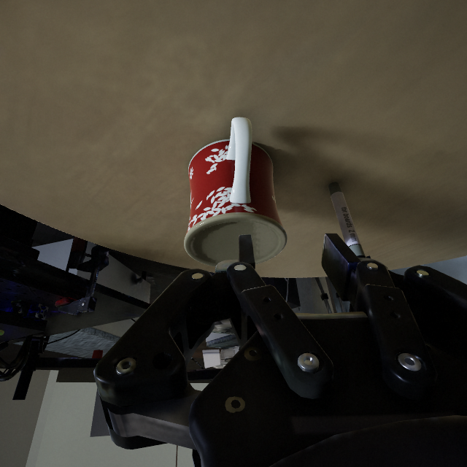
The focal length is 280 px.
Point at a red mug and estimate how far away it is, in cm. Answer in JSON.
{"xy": [244, 176], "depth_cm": 22.3}
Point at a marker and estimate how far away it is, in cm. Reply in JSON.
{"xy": [346, 217], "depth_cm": 30.2}
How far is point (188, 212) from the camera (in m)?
0.37
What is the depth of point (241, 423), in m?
0.06
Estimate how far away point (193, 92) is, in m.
0.23
